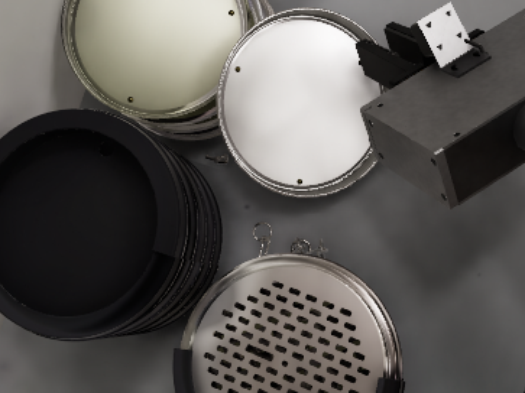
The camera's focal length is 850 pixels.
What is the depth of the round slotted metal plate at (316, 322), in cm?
57.6
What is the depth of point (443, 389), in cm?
64.7
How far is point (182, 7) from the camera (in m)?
0.664
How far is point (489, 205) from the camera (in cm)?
65.9
